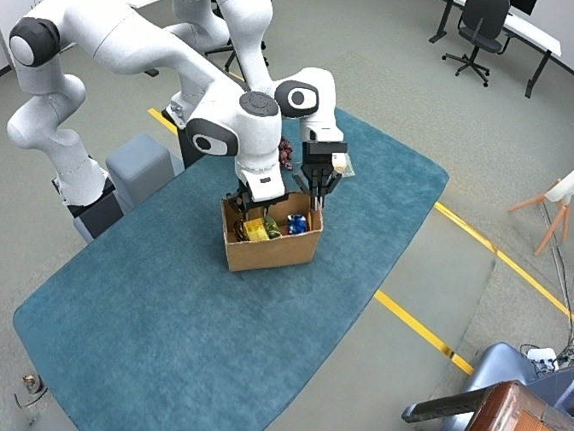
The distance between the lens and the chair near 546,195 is 1773 millimetres.
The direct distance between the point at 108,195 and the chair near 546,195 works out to 2396 millimetres.
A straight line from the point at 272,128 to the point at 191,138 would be 152 millimetres long.
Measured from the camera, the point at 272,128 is 575 millimetres away.
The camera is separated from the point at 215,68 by 626 millimetres.
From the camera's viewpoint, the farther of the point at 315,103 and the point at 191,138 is the point at 315,103.
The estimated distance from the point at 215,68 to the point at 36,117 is 479 millimetres.
